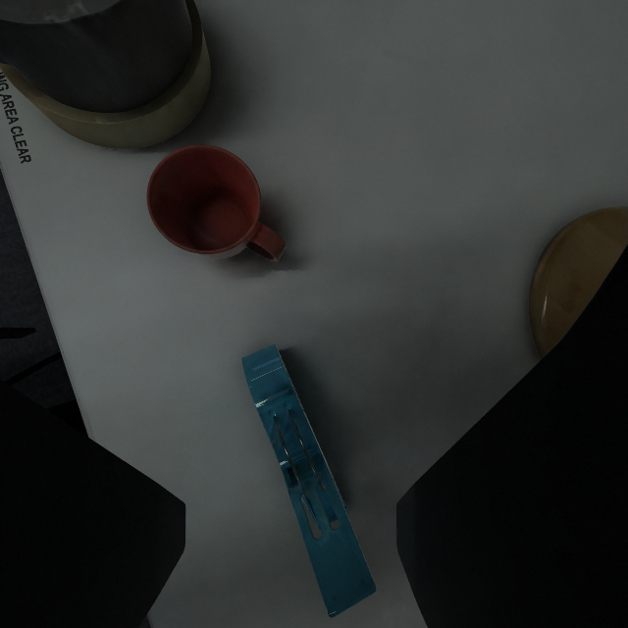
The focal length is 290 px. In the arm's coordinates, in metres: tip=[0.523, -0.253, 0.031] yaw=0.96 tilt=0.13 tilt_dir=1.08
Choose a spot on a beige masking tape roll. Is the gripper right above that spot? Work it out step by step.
Beige masking tape roll: at (175, 108)
Going straight down, the gripper lands at: (283, 424)
Offset right in the picture: about -0.067 m
Offset up in the picture: about 0.184 m
Picture right, in the arm's axes = (cos(yaw), sin(yaw)) = (cos(0.96), sin(0.96)) = (0.574, 0.819)
Picture up, in the arm's axes = (-sin(yaw), cos(yaw)) = (-0.819, 0.574)
Move = offset right * picture right + offset up * picture up = -0.067 * (0.574, 0.819) + 0.184 * (-0.819, 0.574) = (-0.189, 0.051) m
Target = tip + move = (0.523, -0.253) + (-0.189, 0.051) = (0.334, -0.202) m
Distance to move = sqrt((-0.189)^2 + 0.051^2) = 0.196 m
Lined up (within 0.02 m)? 0.196 >= 0.02, so no
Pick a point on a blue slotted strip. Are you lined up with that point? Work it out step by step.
Blue slotted strip: at (298, 456)
Going straight down, the gripper lands at: (283, 424)
Offset right in the picture: about 0.008 m
Offset up in the picture: about -0.016 m
Picture right, in the arm's axes = (cos(yaw), sin(yaw)) = (cos(0.96), sin(0.96)) = (0.574, 0.819)
Picture up, in the arm's axes = (-sin(yaw), cos(yaw)) = (-0.819, 0.574)
Move = offset right * picture right + offset up * picture up = 0.008 * (0.574, 0.819) + (-0.016) * (-0.819, 0.574) = (0.018, -0.003) m
Target = tip + move = (0.523, -0.253) + (0.018, -0.003) = (0.541, -0.256) m
Distance to move = sqrt(0.018^2 + (-0.003)^2) = 0.018 m
Lined up (within 0.02 m)? 0.018 < 0.02, so yes
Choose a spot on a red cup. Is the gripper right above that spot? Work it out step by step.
Red cup: at (186, 187)
Going straight down, the gripper lands at: (283, 424)
Offset right in the picture: about -0.059 m
Offset up in the picture: about 0.135 m
Picture right, in the arm's axes = (cos(yaw), sin(yaw)) = (cos(0.96), sin(0.96)) = (0.574, 0.819)
Picture up, in the arm's axes = (-sin(yaw), cos(yaw)) = (-0.819, 0.574)
Move = offset right * picture right + offset up * picture up = -0.059 * (0.574, 0.819) + 0.135 * (-0.819, 0.574) = (-0.144, 0.029) m
Target = tip + move = (0.523, -0.253) + (-0.144, 0.029) = (0.379, -0.224) m
Distance to move = sqrt((-0.144)^2 + 0.029^2) = 0.147 m
Lined up (within 0.02 m)? 0.147 >= 0.02, so no
